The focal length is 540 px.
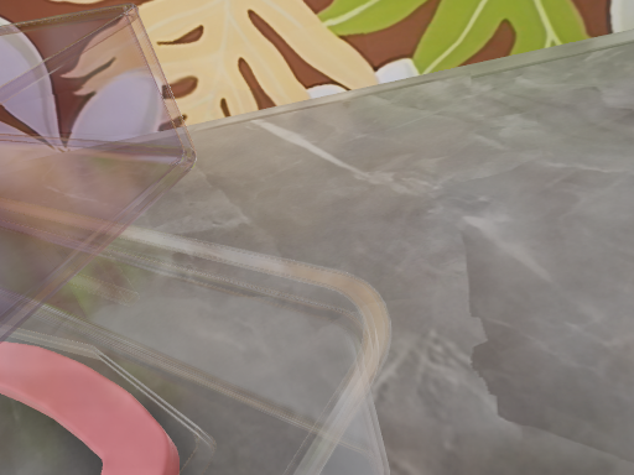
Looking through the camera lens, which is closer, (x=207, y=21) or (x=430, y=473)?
(x=430, y=473)

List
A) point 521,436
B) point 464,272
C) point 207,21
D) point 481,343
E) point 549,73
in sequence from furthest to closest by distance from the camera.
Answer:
1. point 207,21
2. point 549,73
3. point 464,272
4. point 481,343
5. point 521,436

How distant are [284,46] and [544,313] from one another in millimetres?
239

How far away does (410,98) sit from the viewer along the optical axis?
281 mm

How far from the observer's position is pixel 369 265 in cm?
20.0

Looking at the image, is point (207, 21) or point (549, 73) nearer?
point (549, 73)

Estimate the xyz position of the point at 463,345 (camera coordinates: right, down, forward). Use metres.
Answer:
(0.044, 0.032, 0.162)

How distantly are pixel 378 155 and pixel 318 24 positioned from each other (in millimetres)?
115

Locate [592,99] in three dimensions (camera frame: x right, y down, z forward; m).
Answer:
(0.117, -0.059, 0.230)

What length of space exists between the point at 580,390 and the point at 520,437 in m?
0.020

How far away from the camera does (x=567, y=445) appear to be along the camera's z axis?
5.19 inches

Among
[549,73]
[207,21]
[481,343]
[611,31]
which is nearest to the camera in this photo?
[481,343]

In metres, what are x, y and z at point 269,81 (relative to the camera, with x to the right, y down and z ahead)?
(-0.031, -0.102, 0.352)

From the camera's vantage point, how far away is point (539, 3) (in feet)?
0.954

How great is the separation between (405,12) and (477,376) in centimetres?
22.7

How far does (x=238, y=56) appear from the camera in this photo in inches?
13.56

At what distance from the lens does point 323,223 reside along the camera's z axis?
22.8 centimetres

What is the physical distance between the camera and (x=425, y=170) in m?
0.232

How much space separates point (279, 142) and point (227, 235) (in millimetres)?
72

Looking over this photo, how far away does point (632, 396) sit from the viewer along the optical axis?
0.444 ft

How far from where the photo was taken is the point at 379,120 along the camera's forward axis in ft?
0.902

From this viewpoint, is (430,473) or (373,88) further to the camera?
(373,88)
